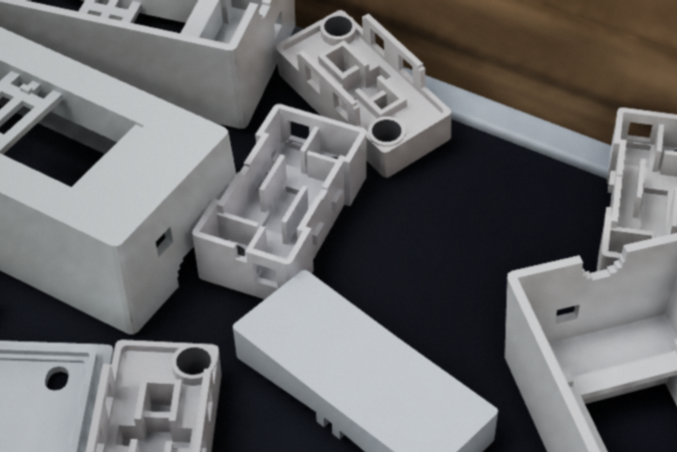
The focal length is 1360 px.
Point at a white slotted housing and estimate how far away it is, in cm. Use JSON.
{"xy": [108, 206], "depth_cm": 23.5}
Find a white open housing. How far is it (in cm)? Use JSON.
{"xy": [672, 341], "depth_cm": 25.3}
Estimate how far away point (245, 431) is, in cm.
23.7
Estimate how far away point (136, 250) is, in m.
0.235
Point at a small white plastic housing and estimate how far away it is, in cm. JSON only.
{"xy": [342, 79], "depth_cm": 27.8}
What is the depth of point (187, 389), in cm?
23.3
